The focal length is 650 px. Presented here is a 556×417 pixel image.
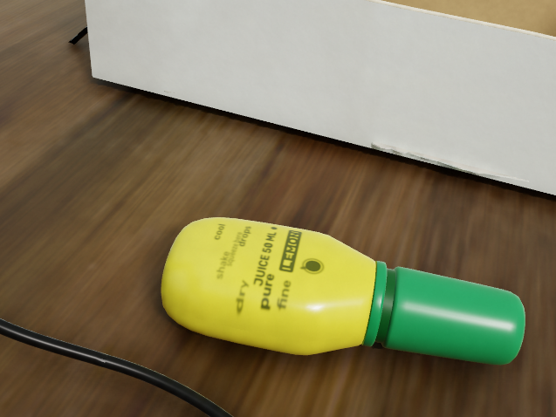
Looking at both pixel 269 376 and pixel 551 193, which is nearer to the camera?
pixel 269 376

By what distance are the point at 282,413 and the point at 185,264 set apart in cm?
4.6

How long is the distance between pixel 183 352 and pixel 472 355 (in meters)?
0.078

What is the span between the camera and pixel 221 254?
174mm

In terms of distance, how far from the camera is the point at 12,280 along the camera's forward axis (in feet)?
0.641

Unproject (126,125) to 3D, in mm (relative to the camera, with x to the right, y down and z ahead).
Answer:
(-63, -35, 273)

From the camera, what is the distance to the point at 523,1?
372 mm

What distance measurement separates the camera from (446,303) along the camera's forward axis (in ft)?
0.562

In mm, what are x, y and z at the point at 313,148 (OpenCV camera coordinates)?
(15, -25, 272)

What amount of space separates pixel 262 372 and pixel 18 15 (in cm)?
26.6

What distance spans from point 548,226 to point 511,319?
0.087 meters

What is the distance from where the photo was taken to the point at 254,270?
0.171m

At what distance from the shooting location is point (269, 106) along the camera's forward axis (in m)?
0.272

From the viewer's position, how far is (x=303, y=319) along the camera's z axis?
166 mm

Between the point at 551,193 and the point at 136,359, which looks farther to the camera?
the point at 551,193

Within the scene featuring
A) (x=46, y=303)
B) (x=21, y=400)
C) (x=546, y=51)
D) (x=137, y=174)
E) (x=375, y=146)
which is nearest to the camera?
(x=21, y=400)

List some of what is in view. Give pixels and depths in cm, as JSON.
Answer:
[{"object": "yellow bottle", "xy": [268, 276], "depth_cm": 17.0}]

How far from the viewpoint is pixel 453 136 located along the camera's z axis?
253mm
